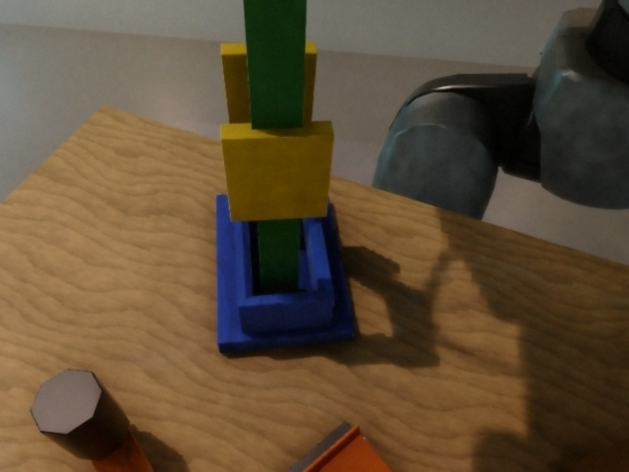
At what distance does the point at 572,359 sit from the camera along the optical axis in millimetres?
169

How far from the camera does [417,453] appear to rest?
0.483 ft

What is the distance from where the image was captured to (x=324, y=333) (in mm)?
161

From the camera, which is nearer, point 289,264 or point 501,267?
point 289,264

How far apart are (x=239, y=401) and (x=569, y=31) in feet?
1.078

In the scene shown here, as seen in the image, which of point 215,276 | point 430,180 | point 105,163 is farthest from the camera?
point 430,180

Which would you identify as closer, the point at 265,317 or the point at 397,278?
the point at 265,317

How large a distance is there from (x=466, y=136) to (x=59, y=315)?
0.284 m

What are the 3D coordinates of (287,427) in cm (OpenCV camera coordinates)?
(-0.8, 6.0, 15.0)

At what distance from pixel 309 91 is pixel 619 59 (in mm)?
254

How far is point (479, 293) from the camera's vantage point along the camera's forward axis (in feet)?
0.601

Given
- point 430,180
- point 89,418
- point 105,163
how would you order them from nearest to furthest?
point 89,418
point 105,163
point 430,180

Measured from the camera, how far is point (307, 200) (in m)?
0.126

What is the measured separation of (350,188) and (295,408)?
99 millimetres

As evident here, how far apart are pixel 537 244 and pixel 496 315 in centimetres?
4.2

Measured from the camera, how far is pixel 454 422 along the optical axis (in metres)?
0.154

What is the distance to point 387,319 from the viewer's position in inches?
6.87

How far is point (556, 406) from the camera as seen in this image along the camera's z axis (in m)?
0.158

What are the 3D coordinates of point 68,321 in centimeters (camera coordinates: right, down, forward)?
(-8.6, 3.0, 16.7)

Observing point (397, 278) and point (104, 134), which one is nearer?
point (397, 278)

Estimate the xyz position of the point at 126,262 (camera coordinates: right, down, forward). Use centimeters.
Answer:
(-7.2, 1.0, 18.3)

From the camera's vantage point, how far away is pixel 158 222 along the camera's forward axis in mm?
196

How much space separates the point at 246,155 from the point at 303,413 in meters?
0.086
